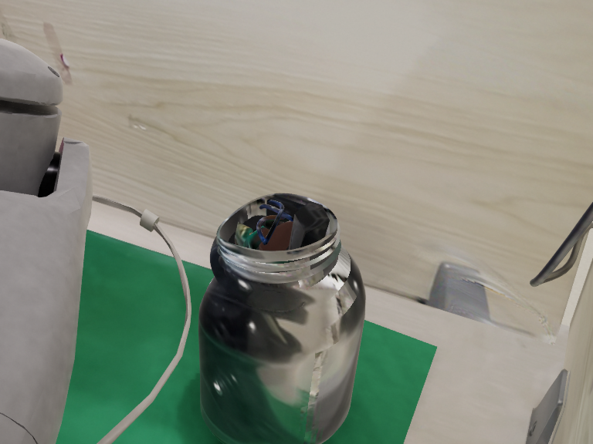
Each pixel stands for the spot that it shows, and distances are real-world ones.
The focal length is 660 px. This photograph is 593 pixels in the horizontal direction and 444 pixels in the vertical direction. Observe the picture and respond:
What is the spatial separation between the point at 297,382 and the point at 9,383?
23.9 cm

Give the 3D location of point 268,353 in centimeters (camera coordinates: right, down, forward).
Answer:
(-1.6, 7.3, 36.8)

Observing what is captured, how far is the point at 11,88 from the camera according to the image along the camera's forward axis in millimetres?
235

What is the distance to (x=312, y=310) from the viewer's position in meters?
0.36

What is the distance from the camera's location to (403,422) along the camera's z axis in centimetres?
45.7

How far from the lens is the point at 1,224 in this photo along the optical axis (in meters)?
0.19

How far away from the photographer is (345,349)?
383 millimetres

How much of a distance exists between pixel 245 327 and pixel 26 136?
169 millimetres

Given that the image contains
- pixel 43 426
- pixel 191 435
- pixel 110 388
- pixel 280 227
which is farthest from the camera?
pixel 110 388

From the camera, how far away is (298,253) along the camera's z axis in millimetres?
346

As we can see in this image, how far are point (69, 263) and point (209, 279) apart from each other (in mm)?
377

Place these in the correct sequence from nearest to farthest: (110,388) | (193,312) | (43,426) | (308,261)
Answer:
(43,426), (308,261), (110,388), (193,312)

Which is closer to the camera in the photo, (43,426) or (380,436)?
(43,426)

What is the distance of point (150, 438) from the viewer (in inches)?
17.41

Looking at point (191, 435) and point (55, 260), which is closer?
point (55, 260)

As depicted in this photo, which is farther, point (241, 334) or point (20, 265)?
point (241, 334)

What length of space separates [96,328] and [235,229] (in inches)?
7.58

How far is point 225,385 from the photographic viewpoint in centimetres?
39.5

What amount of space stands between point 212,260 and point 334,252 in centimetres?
7.2

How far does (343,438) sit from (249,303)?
144 mm

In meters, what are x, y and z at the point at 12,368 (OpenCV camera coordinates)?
(-0.068, 0.035, 0.157)

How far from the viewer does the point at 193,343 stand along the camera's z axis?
51.2cm

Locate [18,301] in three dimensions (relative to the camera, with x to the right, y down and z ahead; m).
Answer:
(-0.072, 0.021, 0.171)
